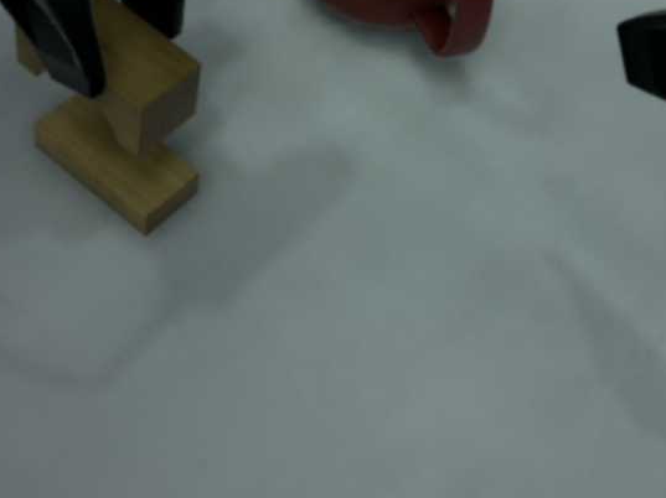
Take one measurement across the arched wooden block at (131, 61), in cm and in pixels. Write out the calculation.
Physical span ≈ 3.2 cm
Opposite edges: (99, 103), (156, 29)
Span in the image = √((156 − 99)² + (103 − 29)²) = 93 px
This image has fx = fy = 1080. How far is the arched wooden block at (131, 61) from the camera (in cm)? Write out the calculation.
Depth = focal length × physical span ÷ span in the image = 1080 × 3.2 ÷ 93 = 37.2 cm
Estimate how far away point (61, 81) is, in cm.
35.5
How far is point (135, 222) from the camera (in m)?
0.40
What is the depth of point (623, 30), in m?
0.33
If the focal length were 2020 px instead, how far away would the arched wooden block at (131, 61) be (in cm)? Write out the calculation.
Depth = focal length × physical span ÷ span in the image = 2020 × 3.2 ÷ 93 = 69.5 cm
